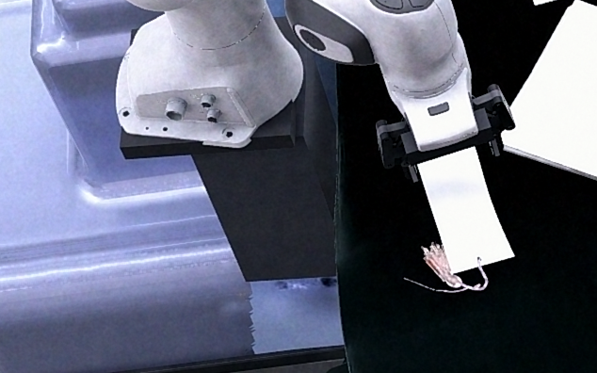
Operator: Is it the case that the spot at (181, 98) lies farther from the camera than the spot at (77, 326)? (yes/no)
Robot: no
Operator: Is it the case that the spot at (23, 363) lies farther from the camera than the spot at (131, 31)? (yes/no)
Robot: yes
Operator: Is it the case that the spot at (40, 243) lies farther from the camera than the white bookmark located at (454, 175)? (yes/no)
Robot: yes
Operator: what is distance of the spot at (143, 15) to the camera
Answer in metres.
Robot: around 2.60 m
